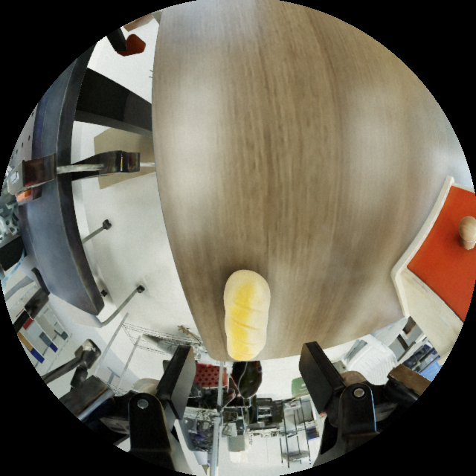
Check whether the point at (x=60, y=259) sits less than 9.8 centimeters away from the jaw tips.

no

Check whether the yellow toy bread sits less than 4 centimeters away from the jaw tips.

yes

Check whether the point at (x=65, y=257) sits less than 30 centimeters away from the jaw tips.

yes

Check whether the point at (x=294, y=271) sits less than 13 centimeters away from the jaw tips.

yes

